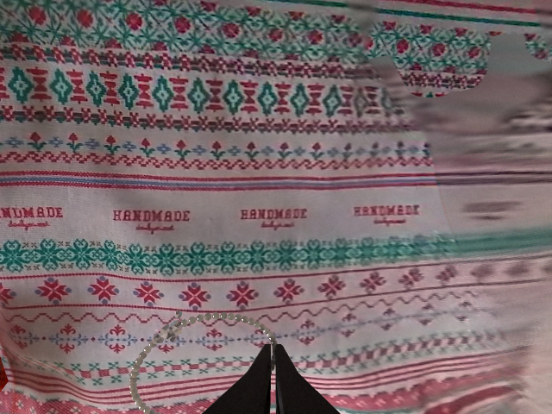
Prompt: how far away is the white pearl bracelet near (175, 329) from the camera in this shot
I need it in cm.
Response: Approximately 12 cm.

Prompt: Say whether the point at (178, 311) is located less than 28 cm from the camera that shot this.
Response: Yes.

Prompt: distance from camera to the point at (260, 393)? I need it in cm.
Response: Approximately 9 cm.

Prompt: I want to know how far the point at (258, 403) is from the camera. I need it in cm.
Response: Approximately 9 cm.

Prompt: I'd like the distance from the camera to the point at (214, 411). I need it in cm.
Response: Approximately 8 cm.

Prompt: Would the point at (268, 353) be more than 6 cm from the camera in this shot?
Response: Yes.

